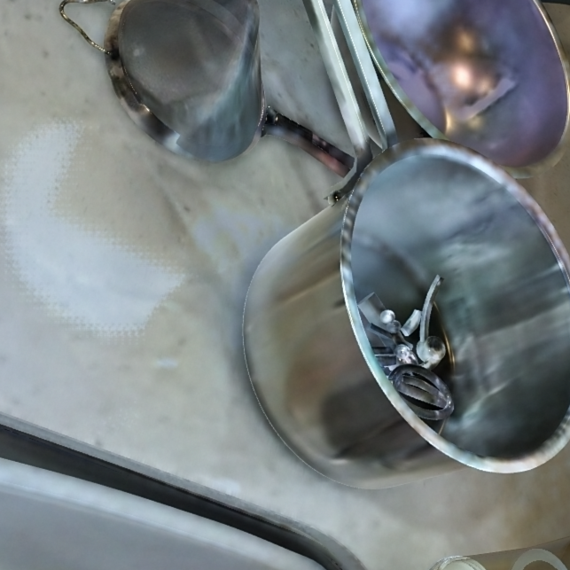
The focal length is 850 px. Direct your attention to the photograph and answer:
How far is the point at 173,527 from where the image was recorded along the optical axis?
43.1 centimetres

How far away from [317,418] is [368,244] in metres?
0.150

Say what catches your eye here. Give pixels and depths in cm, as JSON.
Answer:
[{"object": "small strainer", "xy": [193, 68], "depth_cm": 45.4}, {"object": "metal utensil", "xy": [408, 364], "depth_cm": 49.3}, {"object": "steel pot", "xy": [541, 325], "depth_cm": 48.5}]

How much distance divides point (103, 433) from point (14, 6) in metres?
0.227

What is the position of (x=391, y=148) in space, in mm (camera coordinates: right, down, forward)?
(53, -67, 418)

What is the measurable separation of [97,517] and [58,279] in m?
0.120

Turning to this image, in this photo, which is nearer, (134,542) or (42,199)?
(42,199)

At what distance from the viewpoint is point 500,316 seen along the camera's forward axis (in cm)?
51.0

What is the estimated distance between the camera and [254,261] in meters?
0.483

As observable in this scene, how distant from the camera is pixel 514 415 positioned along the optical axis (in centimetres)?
47.2

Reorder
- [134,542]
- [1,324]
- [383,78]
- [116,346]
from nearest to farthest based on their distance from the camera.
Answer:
[1,324] < [116,346] < [134,542] < [383,78]

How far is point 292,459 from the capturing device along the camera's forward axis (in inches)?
17.92

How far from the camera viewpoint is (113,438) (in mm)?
401

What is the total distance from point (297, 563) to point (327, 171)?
0.239m

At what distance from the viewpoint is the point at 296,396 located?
0.420 meters

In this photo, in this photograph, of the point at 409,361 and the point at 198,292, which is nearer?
the point at 198,292

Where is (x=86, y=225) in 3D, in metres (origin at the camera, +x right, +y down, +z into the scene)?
(-0.100, -0.030, 0.428)

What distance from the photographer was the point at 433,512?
1.647 ft
